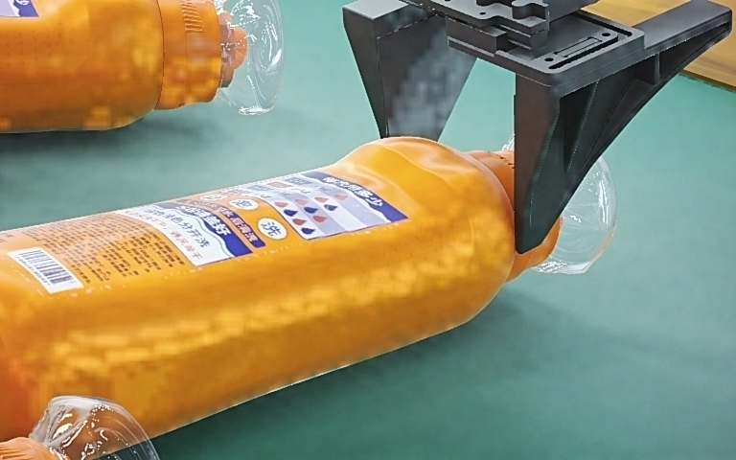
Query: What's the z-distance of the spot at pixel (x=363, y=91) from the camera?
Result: Roughly 109.7 centimetres.
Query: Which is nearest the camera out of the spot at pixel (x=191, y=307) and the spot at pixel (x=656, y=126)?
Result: The spot at pixel (x=191, y=307) is nearer the lens.
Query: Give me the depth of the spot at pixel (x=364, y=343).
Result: It's 81.9 centimetres away.
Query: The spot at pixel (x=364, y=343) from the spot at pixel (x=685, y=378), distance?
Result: Straight line: 13.7 centimetres.
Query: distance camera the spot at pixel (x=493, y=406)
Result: About 83.5 centimetres from the camera.
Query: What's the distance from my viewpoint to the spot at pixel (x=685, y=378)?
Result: About 87.0 centimetres from the camera.
